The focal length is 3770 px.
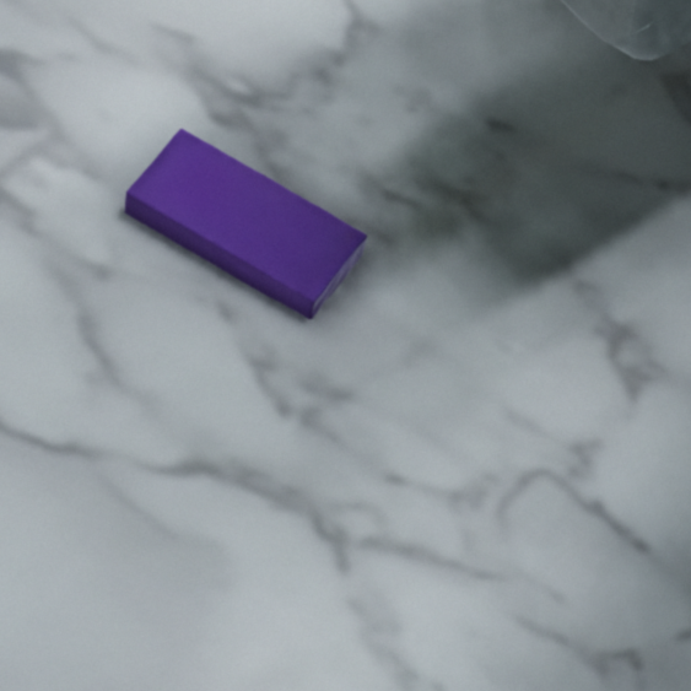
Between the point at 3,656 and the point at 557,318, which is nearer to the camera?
the point at 3,656

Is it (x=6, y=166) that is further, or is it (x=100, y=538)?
(x=6, y=166)

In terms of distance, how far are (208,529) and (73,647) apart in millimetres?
35

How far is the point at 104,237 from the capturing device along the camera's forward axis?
723mm

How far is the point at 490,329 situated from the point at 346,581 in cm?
6.4

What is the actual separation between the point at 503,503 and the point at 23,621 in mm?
92

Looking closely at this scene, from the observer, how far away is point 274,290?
71.7 centimetres

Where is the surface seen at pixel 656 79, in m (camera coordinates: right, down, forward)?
(0.063, -0.054, 0.759)

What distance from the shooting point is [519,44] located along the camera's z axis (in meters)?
0.761

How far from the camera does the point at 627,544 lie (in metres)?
0.697

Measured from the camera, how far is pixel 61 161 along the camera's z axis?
0.732 metres

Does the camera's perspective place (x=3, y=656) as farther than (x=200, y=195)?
No

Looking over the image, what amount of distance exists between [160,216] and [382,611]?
92 mm

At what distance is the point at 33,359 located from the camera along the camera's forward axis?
2.317 feet

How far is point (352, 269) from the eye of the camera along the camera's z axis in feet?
2.380

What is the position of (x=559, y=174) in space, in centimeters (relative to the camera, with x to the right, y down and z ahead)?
(4.2, -3.4, 74.3)

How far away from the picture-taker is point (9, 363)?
705mm
